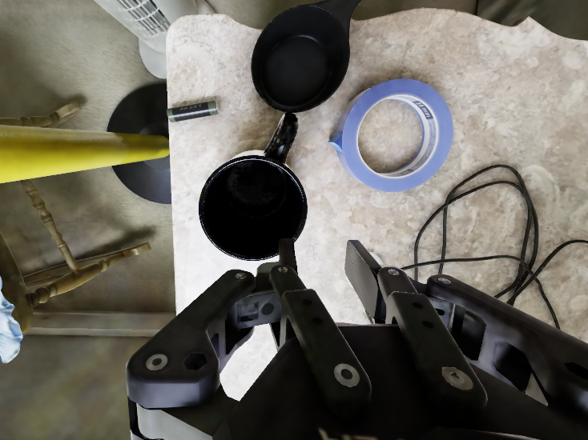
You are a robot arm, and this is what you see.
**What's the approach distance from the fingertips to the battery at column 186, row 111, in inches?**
4.9in.

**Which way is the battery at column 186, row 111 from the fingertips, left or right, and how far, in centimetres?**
Left: 10.9cm.

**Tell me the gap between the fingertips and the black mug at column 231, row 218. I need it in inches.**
5.1in.

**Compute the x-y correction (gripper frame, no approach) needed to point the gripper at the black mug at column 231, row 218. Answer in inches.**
Left: 2.6in; down: 0.5in.

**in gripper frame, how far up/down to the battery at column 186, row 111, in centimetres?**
Up: 9.2cm.

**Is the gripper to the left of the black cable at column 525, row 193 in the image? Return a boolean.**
True

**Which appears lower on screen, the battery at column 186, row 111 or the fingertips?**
The fingertips.

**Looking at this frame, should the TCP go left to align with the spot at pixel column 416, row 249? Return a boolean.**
False

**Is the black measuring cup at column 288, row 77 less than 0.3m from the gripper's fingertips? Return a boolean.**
True

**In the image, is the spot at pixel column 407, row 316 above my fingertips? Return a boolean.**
False.

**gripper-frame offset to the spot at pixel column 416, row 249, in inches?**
Right: 5.5in; down: 2.2in; forward: 5.3in.

